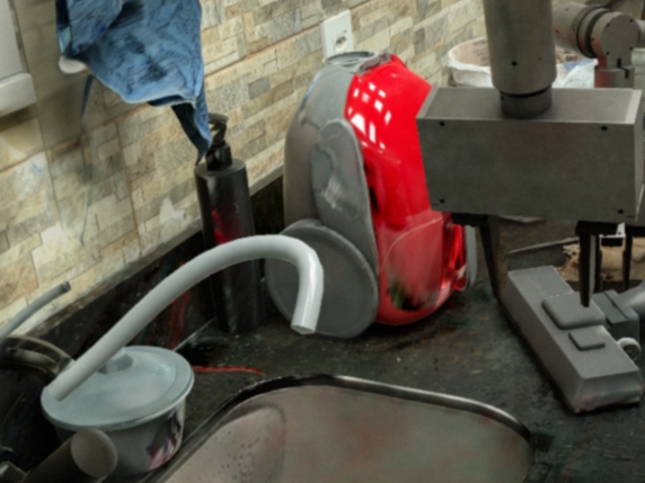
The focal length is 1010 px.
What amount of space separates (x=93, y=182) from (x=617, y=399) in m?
0.578

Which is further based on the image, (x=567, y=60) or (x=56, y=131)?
(x=567, y=60)

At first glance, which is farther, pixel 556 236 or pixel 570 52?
pixel 570 52

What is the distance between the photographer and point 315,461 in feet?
3.800

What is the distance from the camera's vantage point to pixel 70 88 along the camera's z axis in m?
1.025

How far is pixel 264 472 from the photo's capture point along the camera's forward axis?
45.16 inches

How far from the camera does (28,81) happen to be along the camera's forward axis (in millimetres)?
946

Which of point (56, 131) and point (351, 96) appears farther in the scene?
point (351, 96)

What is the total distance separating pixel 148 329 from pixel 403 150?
0.351 m

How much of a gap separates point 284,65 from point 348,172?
0.350 metres

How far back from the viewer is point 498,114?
2.278 ft

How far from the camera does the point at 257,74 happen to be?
1332 mm

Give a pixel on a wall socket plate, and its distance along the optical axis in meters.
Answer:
(332,20), 1.480 meters

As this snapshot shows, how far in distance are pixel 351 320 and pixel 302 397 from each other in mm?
106

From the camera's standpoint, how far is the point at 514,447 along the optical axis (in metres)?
1.014

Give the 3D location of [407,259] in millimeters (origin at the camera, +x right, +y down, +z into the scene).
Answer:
(94, 20, 1113)

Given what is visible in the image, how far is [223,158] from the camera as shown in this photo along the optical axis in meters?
1.142

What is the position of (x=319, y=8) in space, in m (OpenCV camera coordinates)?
(-0.004, -0.340, 1.465)
